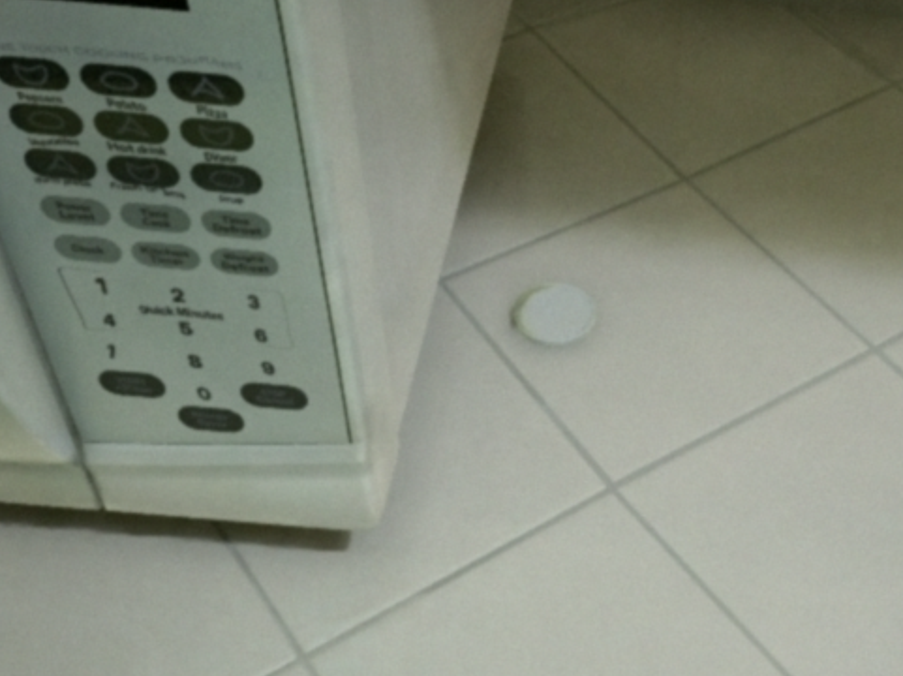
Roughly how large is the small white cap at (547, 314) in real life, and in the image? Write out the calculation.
Physical span ≈ 2.8 cm
Endpoints: (512, 314), (595, 314)
Span in the image = 595 - 512 = 83 px
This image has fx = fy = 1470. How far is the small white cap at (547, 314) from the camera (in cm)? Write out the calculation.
Distance = focal length * physical span / span in the image = 1470 * 2.8 / 83 = 49.6 cm
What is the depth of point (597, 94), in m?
0.598
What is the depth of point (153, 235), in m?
0.338
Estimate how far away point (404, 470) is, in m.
0.463
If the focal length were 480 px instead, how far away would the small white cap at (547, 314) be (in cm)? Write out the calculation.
Distance = focal length * physical span / span in the image = 480 * 2.8 / 83 = 16.2 cm
